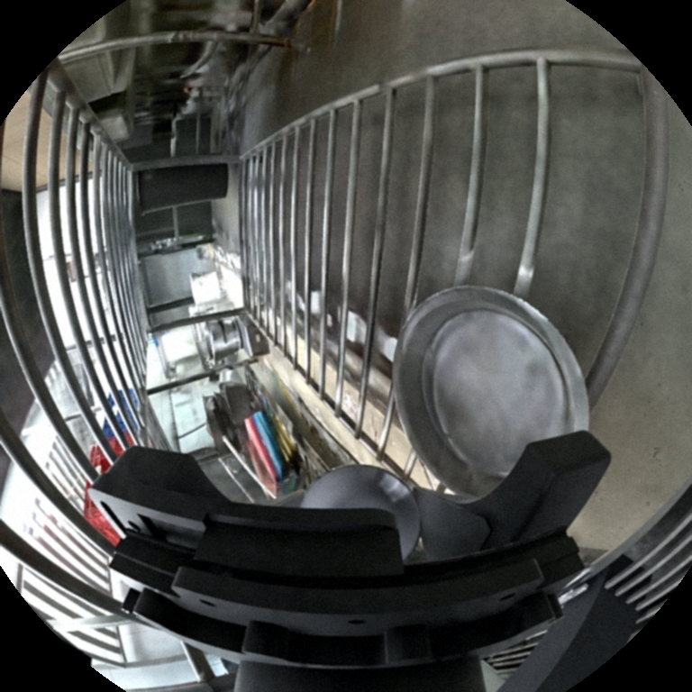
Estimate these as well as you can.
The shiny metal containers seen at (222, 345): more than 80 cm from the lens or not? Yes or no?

Yes

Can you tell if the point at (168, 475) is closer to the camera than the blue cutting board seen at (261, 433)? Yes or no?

Yes

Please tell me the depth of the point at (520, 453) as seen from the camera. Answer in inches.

10.5 in

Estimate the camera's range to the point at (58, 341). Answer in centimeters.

19.8 cm

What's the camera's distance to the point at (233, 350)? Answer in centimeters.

143.0 cm

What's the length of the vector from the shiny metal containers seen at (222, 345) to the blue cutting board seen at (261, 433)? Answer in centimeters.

57.9 cm

